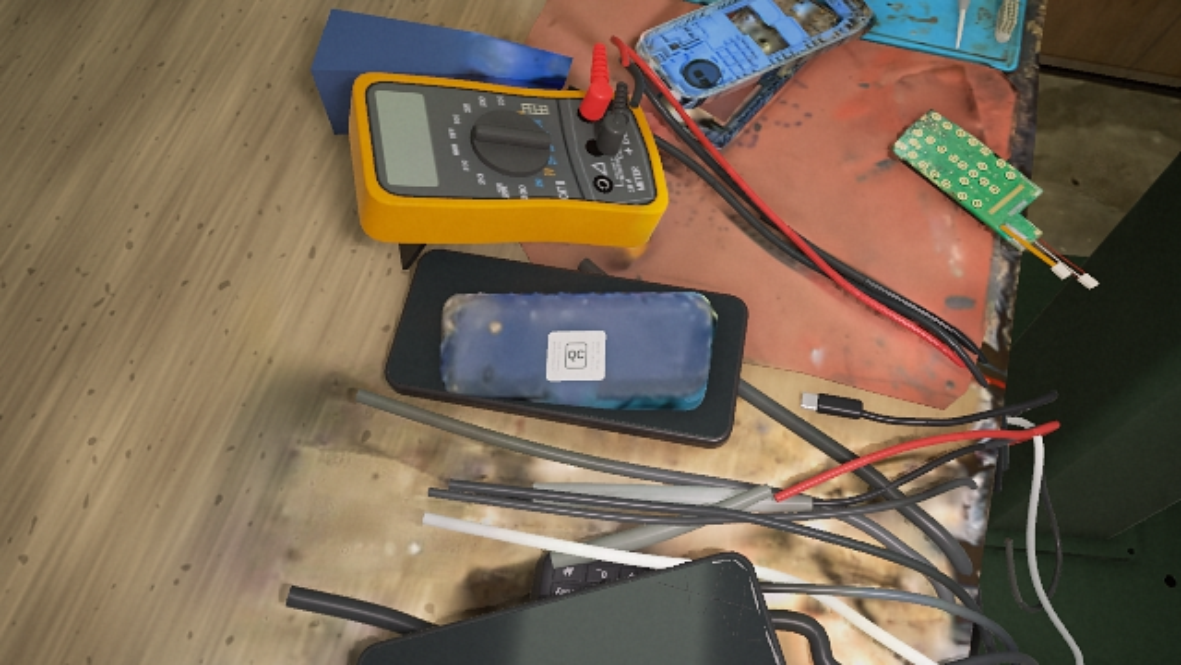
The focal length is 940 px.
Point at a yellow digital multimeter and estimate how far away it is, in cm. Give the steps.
Location: (530, 154)
Edges: (354, 178), (654, 140)
Span in the image = sqrt((654 - 354)**2 + (178 - 140)**2) = 302 px
Physical span ~ 14.9 cm
Depth = focal length * physical span / span in the image = 940 * 14.9 / 302 = 46.4 cm
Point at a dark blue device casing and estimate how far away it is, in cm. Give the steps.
Location: (526, 342)
Edges: (441, 350), (711, 350)
Span in the image = 711 - 441 = 270 px
Physical span ~ 12.5 cm
Depth = focal length * physical span / span in the image = 940 * 12.5 / 270 = 43.5 cm
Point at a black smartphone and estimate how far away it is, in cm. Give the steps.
Location: (469, 272)
Edges: (400, 315), (739, 375)
Span in the image = sqrt((739 - 400)**2 + (375 - 315)**2) = 344 px
Physical span ~ 16.4 cm
Depth = focal length * physical span / span in the image = 940 * 16.4 / 344 = 44.8 cm
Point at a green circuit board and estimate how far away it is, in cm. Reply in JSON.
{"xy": [953, 154], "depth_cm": 49.1}
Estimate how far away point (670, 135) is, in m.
0.512
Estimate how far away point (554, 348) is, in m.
0.435
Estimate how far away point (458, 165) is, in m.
0.425
